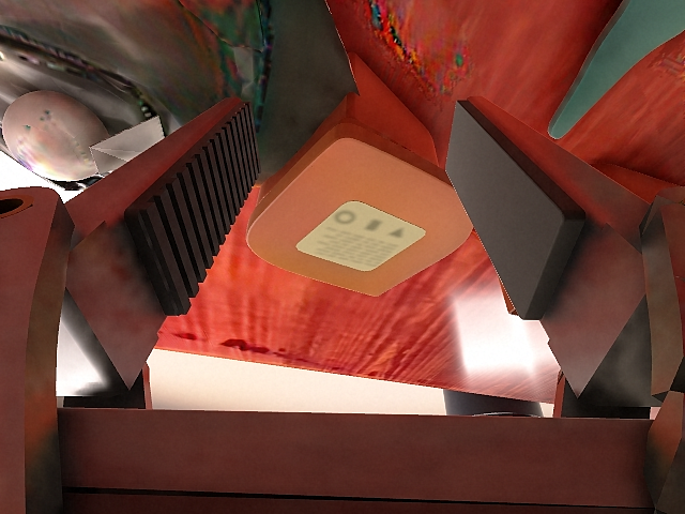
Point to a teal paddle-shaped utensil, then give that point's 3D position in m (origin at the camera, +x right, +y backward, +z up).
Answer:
(633, 25), at (0.127, -0.157, 0.101)

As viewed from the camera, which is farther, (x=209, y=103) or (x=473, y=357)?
(x=473, y=357)

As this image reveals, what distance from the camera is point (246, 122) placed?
95mm

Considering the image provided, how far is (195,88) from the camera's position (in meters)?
0.148

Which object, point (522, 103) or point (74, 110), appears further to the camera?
point (522, 103)

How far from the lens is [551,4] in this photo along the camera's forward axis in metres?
0.168

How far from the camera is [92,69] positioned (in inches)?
5.59

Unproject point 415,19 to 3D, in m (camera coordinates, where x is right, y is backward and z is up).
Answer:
(0.035, -0.174, 0.114)

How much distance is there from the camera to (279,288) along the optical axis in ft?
1.197

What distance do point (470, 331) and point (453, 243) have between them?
0.901ft

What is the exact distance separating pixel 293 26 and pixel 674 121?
226mm

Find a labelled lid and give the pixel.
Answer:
[334, 236]

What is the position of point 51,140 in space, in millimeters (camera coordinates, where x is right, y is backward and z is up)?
(-115, -143, 46)

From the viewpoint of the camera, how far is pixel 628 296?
40 millimetres

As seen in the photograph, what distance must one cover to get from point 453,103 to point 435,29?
0.042m

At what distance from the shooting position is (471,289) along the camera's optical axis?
35.8 cm

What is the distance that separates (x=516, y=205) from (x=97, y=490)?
6.3 cm

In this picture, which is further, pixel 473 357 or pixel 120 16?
pixel 473 357

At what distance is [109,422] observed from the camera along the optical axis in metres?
0.024
